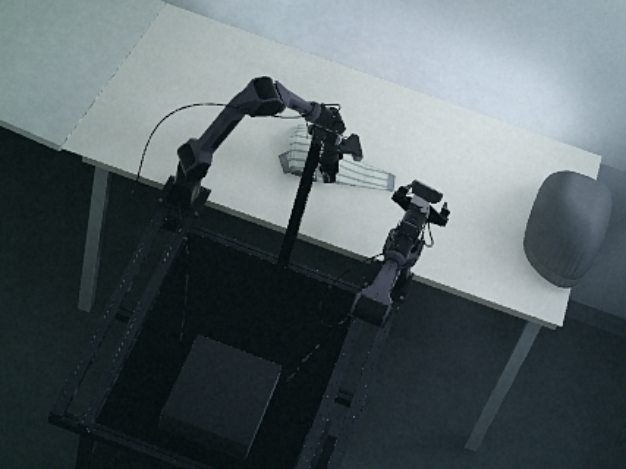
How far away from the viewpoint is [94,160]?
168.87 inches

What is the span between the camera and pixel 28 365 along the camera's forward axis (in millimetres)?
4709

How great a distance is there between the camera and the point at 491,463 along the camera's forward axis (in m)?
4.805

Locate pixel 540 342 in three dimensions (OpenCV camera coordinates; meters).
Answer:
(0.764, 0.363, 5.149)

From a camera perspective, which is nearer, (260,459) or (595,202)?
(260,459)

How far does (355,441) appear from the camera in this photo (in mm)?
4761

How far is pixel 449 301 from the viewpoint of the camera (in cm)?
518.6

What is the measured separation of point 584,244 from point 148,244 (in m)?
1.177

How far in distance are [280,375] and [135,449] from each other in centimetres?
43.7

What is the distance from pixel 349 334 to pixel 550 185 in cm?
72.6

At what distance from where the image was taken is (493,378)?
5.015 metres

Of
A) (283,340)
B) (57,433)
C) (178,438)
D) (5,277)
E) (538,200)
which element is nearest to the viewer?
(178,438)

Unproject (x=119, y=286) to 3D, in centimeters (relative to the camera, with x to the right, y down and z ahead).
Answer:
(-50.5, 13.6, 400.4)

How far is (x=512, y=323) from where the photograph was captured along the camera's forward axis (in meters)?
5.178

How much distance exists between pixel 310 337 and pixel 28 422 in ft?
3.407

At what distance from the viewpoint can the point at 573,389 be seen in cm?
505.2

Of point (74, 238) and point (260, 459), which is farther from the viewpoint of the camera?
point (74, 238)
